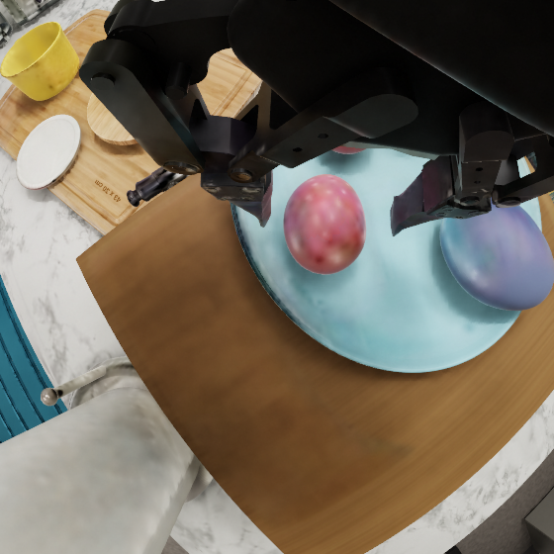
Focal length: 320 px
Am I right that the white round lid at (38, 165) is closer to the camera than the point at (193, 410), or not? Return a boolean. False
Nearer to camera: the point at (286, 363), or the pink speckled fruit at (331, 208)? The pink speckled fruit at (331, 208).
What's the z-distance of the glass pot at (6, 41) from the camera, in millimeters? Around 378 millimeters.
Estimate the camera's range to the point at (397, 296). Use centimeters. Around 21.0 centimeters.
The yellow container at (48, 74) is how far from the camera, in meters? Around 0.301 meters.
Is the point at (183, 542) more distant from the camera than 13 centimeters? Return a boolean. True
